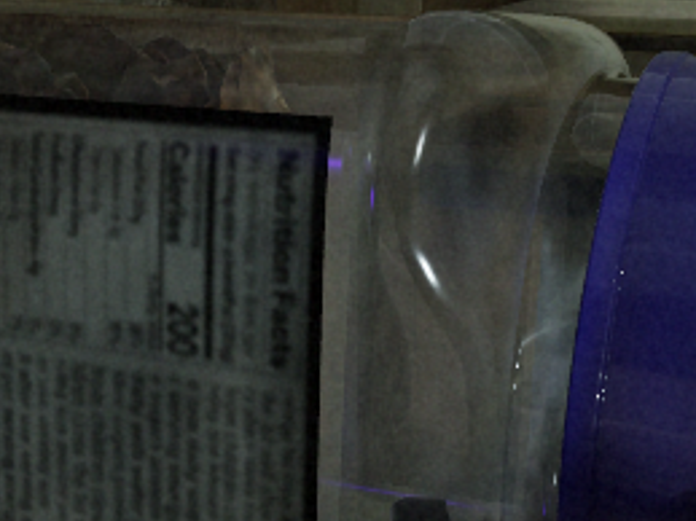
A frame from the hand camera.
(1) When you look at this photo, can you tell me which of the two, the point at [245, 4] or the point at [579, 495], is positioned farther away from the camera that took it? Tell me briefly.
Solution: The point at [245, 4] is the farther one.
(2) How far away does the point at [245, 380] sit from the point where this was shot? Tell me briefly.
Solution: Roughly 19.4 cm from the viewpoint.
(3) Which is closer to where the photo was taken from, the point at [673, 412] or the point at [25, 183]? Tell me briefly.
Solution: The point at [673, 412], it seems.
(4) Depth to the point at [138, 468], please. Tell me briefly.
Solution: Maybe 20.3 cm.
(5) Please report the distance between the lens and the point at [576, 441]. Tell me briefly.
Solution: Close to 17.7 cm.
(6) The point at [245, 4] and the point at [673, 412]: distance? Tell me briefly.
Solution: Around 26.9 cm.
(7) Estimate the real-world distance between the point at [579, 495] and the point at [576, 441]. Tell me briefly.
Solution: I'd say 0.7 cm.
(8) Determine the distance from the point at [245, 380] to the point at [138, 468]. Tell me briefly.
Solution: Somewhere around 2.4 cm.
